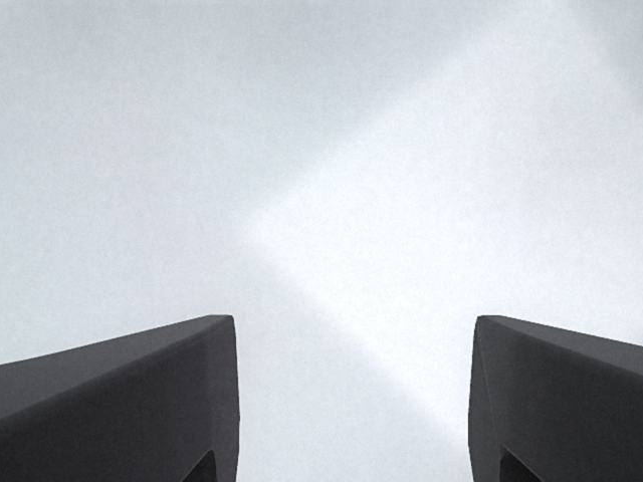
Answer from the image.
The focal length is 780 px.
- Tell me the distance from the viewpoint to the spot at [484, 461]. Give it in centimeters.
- ~7.1 cm
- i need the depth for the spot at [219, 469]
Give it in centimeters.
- ~6.6 cm
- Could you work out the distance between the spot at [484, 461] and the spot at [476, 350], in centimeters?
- ~1.0 cm
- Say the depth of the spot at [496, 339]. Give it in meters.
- ~0.065 m
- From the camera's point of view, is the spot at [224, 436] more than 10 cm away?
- No
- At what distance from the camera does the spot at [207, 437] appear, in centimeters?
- ~6.0 cm
